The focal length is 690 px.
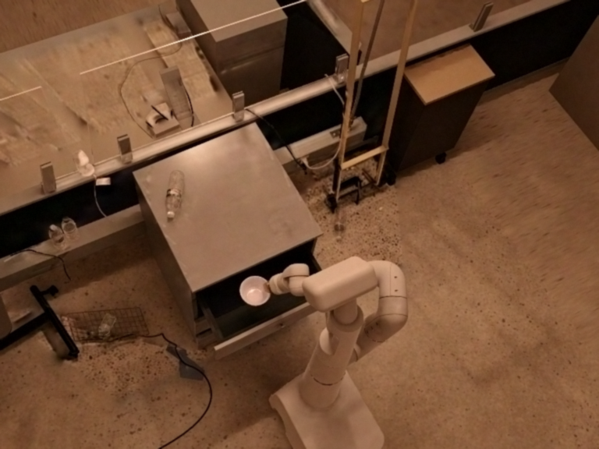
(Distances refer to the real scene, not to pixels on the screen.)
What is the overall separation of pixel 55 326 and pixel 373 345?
1.67 m

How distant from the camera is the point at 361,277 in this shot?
88.06 inches

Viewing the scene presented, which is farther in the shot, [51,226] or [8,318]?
[51,226]

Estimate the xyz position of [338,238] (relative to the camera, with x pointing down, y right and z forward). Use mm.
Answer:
(76, 215, 3831)

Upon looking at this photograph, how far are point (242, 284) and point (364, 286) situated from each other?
0.73 m

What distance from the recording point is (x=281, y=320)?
2.90 meters

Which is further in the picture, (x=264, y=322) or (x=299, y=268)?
(x=264, y=322)

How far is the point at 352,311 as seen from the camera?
2.30m

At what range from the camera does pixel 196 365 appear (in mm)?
3467

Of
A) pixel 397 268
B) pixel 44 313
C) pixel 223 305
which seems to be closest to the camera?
pixel 397 268

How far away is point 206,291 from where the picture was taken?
301.7cm

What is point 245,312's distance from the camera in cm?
299.0

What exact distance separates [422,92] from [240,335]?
1.54 meters

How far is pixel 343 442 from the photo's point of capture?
3.09m

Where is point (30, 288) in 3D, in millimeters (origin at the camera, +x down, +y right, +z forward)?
(321, -1358, 3477)

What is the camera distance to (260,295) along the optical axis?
287.0 centimetres

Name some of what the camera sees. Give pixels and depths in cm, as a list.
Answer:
- clear plastic bottle (174, 186): 288.7 cm
- water bottle (59, 245): 315.1 cm
- white bowl (253, 292): 287.2 cm

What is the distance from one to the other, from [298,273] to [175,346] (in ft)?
3.90
